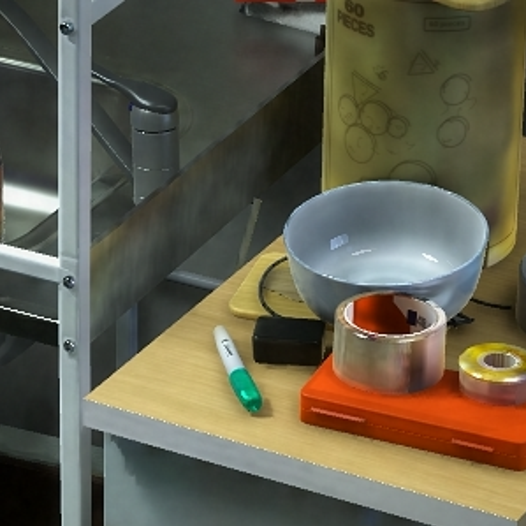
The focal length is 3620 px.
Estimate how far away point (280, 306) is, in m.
3.12
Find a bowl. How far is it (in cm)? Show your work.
Position in the image: (375, 233)
Edges: (286, 256), (486, 247)
Size in the image = sqrt((486 - 286)^2 + (256 - 247)^2) = 200 px
True size: about 17.5 cm
Distance = focal length * true size / size in the image = 3620 * 17.5 / 200 = 316.8 cm
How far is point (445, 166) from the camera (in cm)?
312.9
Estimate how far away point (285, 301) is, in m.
3.12
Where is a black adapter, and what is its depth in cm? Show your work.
Position in the image: (287, 336)
Edges: (251, 338), (325, 343)
Size in the image = sqrt((325 - 251)^2 + (343 - 338)^2) = 74 px
True size: about 6.2 cm
Distance = focal length * true size / size in the image = 3620 * 6.2 / 74 = 303.3 cm
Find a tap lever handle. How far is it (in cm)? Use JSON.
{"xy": [136, 95], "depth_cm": 327.1}
